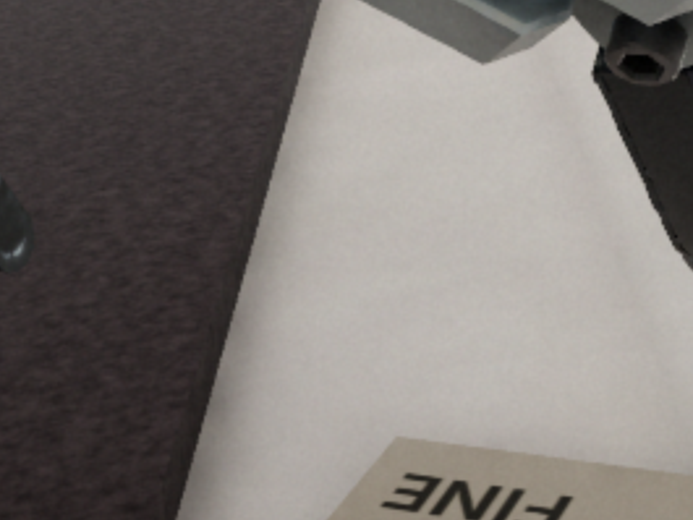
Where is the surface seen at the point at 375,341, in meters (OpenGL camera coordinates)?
(0.005, -0.014, -0.288)

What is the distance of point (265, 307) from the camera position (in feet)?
1.01

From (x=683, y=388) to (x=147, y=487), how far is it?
0.08 metres

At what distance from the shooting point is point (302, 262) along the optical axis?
12.68 inches

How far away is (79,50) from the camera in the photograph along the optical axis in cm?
44.9

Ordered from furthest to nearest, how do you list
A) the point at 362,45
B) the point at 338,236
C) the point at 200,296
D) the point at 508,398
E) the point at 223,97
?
the point at 362,45 > the point at 223,97 > the point at 338,236 > the point at 200,296 > the point at 508,398

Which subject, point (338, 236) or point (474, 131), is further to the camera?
point (474, 131)

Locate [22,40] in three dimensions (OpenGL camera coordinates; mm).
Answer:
(-91, 62, -468)

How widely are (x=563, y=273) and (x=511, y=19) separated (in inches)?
7.76

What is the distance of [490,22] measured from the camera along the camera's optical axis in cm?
10.6

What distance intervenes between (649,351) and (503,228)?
0.06m

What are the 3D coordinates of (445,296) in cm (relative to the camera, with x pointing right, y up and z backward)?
(1.8, -0.7, -29.9)

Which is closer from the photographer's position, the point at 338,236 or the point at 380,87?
the point at 338,236

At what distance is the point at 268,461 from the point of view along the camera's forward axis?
257mm

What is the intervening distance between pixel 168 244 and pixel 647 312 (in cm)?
9.4

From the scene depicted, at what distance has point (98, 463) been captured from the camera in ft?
0.81

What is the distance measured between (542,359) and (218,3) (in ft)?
0.74

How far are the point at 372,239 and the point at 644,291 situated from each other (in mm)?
61

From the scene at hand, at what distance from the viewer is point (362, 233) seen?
330 mm

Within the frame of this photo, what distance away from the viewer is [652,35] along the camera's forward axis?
4.36 inches

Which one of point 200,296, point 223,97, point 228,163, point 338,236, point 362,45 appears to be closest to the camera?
point 200,296

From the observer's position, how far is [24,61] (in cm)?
44.9
